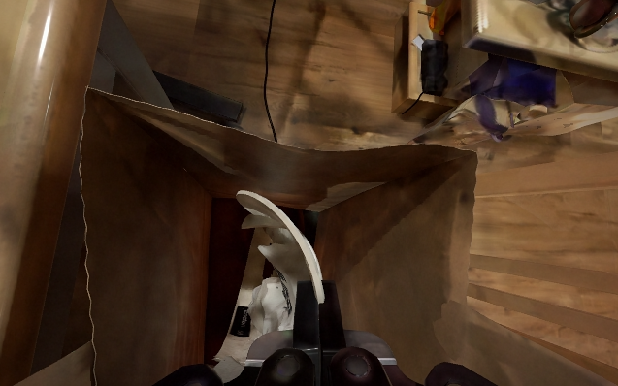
Comparing the surface at (x=117, y=376) with the surface at (x=148, y=274), the object at greater depth is the surface at (x=148, y=274).
The distance from the camera to the surface at (x=212, y=221) minus the distance to the surface at (x=40, y=99) comes out to 291mm.
The estimated distance from the surface at (x=502, y=70) to the surface at (x=148, y=274) is 1207mm.
The surface at (x=558, y=271) appears at a camera distance of 261mm.
